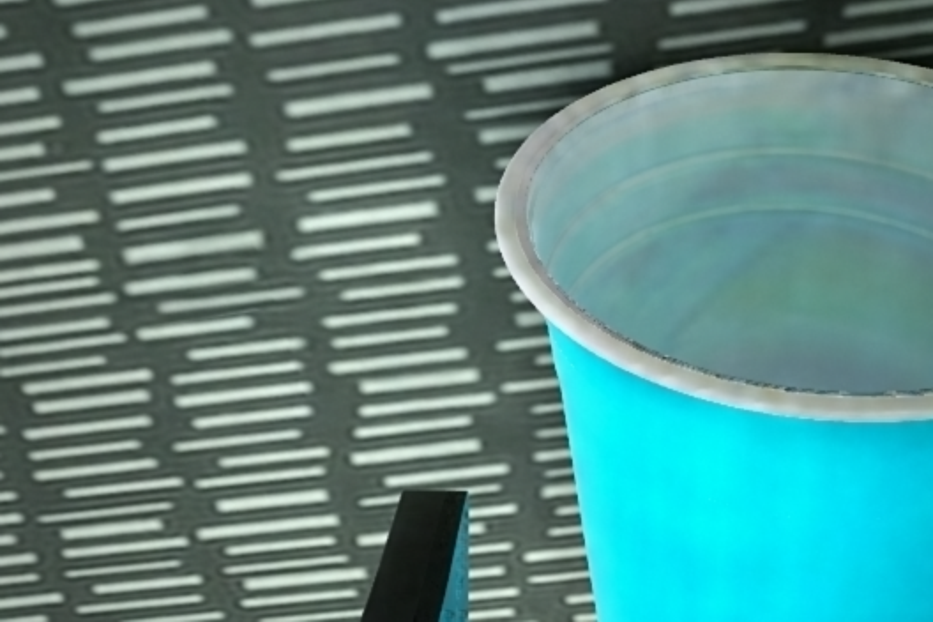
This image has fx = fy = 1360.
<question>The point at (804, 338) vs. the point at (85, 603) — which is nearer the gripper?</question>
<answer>It's the point at (804, 338).</answer>
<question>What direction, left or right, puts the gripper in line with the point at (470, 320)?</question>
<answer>Should be left.</answer>
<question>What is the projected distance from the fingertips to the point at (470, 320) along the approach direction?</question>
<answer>10 centimeters forward.</answer>
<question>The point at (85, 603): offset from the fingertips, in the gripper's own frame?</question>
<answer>Go 14 centimeters left, 8 centimeters down and 12 centimeters forward.</answer>
